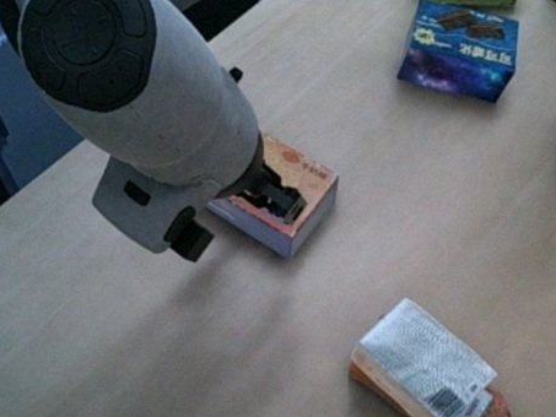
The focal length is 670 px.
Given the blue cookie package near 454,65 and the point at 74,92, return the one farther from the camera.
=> blue cookie package near 454,65
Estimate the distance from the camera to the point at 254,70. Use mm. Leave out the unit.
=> 858
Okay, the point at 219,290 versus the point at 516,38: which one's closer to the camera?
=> point at 219,290
